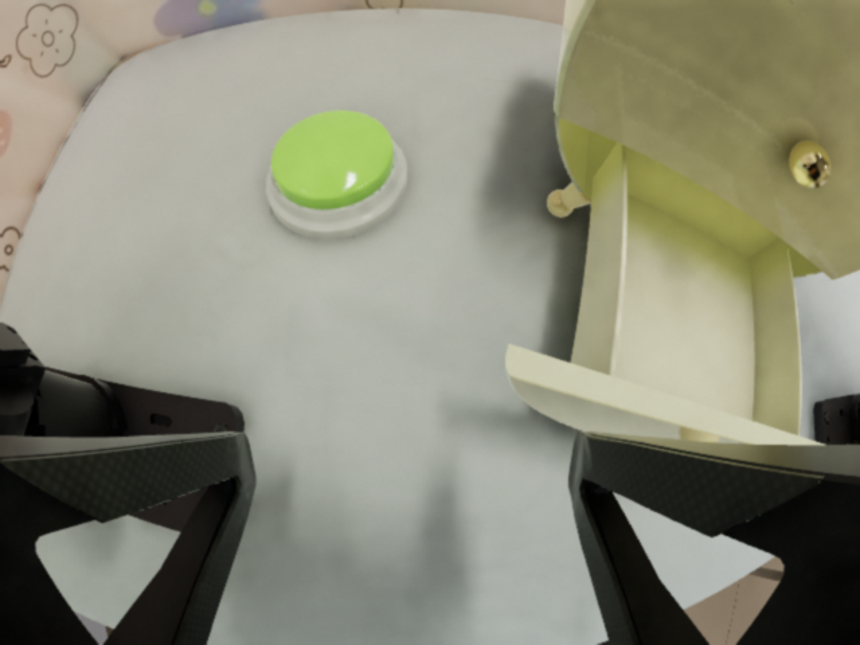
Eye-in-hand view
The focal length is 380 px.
How much farther forward along the gripper's pointing direction is the green button at (364,165) than the fingertips?
1: 0.260 m
2: 0.124 m
-> 2
Where do I need to move, side to side and up and down, to be pointing at the green button at (364,165)?
1: 0.030 m to the left / 0.094 m up
2: 0.030 m to the right / 0.094 m up
3: 0.030 m to the left / 0.094 m down
4: 0.030 m to the right / 0.094 m down
-> 1
For the fingertips, which is closer: point (370,391) or point (622,214)?
1: point (370,391)
2: point (622,214)
-> 1
